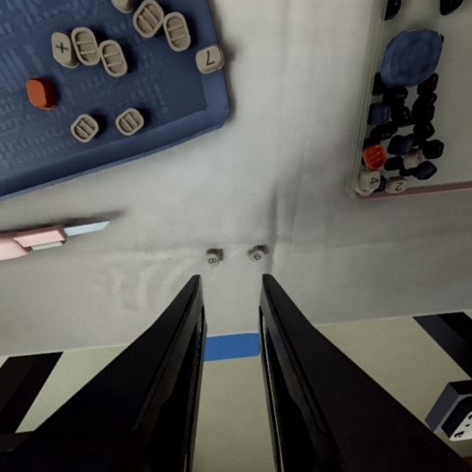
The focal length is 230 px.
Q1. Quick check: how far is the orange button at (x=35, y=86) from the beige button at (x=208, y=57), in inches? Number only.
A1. 2.7

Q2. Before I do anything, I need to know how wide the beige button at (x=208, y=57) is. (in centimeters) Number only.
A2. 1.1

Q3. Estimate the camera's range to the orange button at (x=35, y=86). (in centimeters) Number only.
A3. 8.8

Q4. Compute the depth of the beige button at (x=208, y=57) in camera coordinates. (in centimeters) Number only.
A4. 8.7

